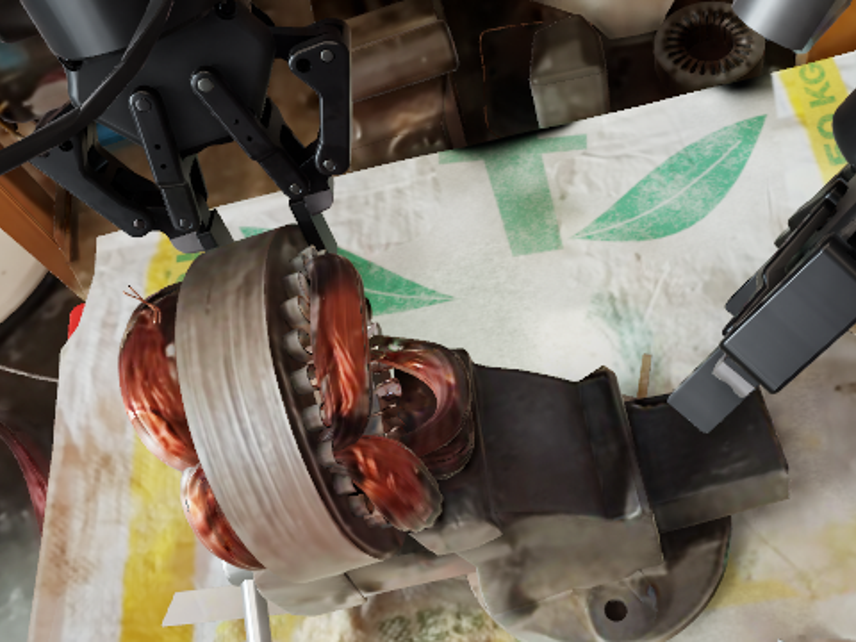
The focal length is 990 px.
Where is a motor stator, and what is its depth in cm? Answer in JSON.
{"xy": [321, 496], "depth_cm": 36.7}
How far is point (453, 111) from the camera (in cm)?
82.6
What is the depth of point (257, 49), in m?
0.384
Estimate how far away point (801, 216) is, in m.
0.422
